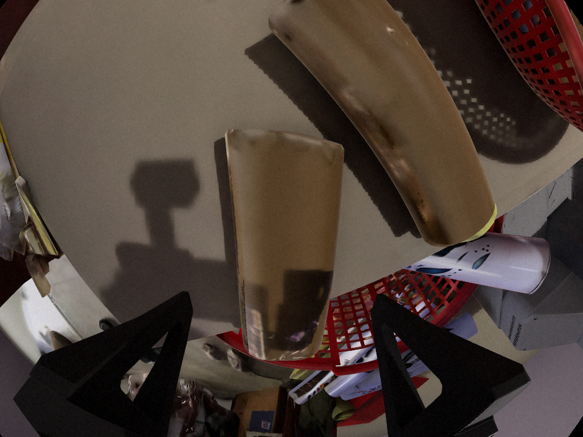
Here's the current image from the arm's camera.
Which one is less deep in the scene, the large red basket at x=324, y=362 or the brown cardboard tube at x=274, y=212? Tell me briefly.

Closer: the brown cardboard tube

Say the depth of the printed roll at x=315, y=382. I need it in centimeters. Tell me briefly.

Close to 58.3 cm.

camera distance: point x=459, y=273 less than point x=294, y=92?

No

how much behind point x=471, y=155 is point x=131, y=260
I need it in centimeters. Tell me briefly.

Close to 8.1 cm.

